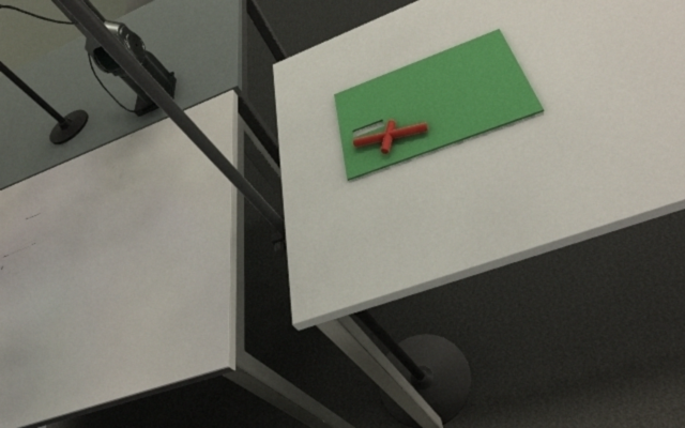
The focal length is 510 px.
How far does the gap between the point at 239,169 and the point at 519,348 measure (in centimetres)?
80.7

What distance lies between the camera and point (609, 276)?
1.28 meters

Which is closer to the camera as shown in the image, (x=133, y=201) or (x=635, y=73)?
(x=635, y=73)

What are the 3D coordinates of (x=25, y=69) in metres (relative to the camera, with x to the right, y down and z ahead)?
(-0.996, -0.455, 1.608)

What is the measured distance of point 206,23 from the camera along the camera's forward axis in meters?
1.31

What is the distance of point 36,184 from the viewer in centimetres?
115.2

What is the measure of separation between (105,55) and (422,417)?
3.315 feet

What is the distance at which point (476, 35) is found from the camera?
87.1cm

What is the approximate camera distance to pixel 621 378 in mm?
1143

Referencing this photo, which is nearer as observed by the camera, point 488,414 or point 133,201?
point 133,201

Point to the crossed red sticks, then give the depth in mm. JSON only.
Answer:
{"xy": [362, 141], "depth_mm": 808}

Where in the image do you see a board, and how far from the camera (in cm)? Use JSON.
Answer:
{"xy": [493, 93], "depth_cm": 77.4}

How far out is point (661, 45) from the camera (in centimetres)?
71.2

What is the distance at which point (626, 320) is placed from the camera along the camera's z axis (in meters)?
1.21

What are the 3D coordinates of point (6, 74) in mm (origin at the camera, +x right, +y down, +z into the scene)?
(-737, -307, 1125)

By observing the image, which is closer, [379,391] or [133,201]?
[133,201]

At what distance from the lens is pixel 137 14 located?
1513 mm

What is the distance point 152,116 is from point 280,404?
27.13 inches

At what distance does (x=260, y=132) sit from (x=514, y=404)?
872 millimetres
